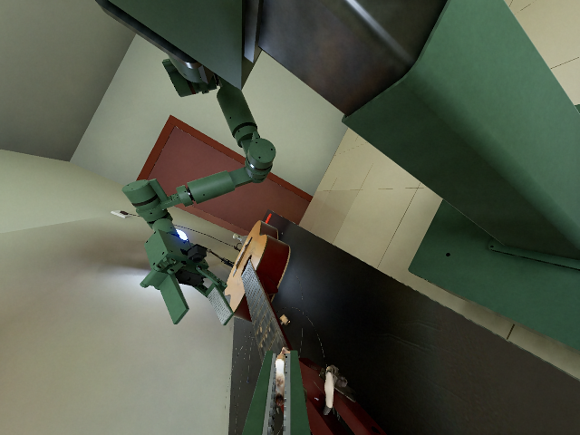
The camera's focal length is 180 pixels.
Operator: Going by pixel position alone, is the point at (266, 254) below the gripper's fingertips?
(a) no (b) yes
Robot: (a)
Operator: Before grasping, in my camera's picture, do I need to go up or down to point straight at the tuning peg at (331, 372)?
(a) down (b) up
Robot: (a)
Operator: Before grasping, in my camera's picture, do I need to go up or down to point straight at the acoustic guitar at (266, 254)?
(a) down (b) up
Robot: (b)
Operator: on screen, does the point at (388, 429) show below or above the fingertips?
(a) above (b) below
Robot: (b)
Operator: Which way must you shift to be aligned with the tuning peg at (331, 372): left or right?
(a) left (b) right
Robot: (b)
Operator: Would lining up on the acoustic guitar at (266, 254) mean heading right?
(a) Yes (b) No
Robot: (b)
